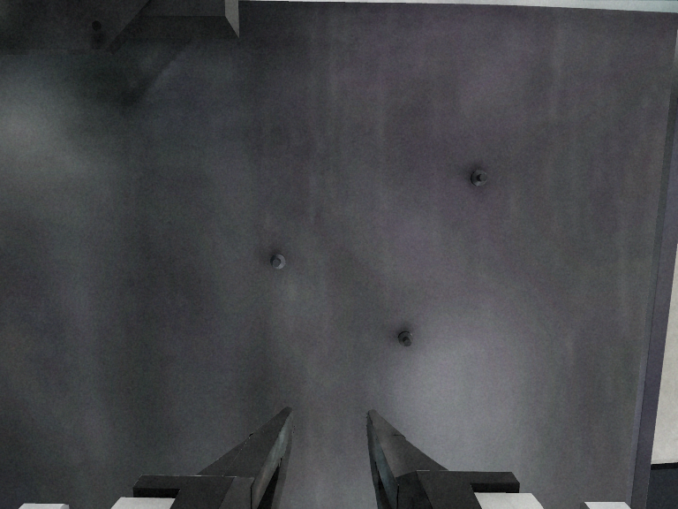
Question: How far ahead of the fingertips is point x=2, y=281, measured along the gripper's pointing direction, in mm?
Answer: about 50 millimetres

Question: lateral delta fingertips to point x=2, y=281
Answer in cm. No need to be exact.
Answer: 18 centimetres to the left

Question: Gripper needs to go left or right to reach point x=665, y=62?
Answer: right

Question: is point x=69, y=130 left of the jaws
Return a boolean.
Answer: true

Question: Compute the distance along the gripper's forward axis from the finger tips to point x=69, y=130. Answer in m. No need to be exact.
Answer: about 0.05 metres

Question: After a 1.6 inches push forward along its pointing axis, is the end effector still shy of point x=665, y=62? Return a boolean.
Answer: true

